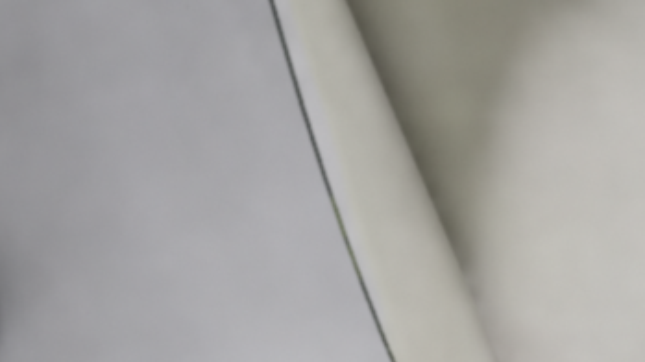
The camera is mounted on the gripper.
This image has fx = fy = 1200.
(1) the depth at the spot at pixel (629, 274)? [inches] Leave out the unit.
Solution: 6.5
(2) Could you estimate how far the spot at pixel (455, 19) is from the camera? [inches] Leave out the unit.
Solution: 5.7
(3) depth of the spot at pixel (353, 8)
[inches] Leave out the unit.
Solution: 5.6
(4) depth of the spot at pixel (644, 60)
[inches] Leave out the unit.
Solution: 5.9
